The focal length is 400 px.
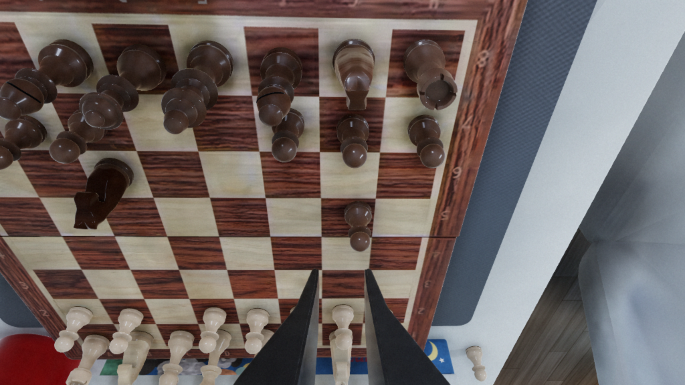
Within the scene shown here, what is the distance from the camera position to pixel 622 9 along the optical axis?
0.19m

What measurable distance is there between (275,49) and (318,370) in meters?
0.27

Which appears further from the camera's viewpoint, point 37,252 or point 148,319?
point 148,319

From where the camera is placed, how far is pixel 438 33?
0.548 ft

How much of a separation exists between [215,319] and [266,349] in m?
0.16

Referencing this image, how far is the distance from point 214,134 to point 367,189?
3.28 inches

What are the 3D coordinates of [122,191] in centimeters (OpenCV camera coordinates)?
(-10.9, -0.1, 20.1)

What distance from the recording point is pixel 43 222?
229 mm

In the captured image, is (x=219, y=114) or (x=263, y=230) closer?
(x=219, y=114)

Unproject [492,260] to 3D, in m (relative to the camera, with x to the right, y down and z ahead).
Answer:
(0.111, 0.050, 0.300)

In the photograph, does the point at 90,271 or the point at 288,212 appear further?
the point at 90,271

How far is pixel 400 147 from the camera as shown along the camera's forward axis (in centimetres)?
20.2

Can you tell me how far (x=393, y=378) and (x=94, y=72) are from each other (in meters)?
0.17

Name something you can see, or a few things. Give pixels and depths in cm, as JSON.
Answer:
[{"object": "dark brown pawn", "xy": [360, 234], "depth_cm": 20.7}, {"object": "white pawn", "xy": [255, 314], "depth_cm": 28.1}, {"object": "dark brown chess queen", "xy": [132, 69], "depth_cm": 16.0}, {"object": "dark brown rook", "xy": [420, 57], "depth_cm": 16.2}]

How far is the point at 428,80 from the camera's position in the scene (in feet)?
0.47

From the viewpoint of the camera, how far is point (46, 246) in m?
0.24

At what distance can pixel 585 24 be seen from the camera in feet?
0.63

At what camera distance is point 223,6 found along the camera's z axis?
0.16 meters
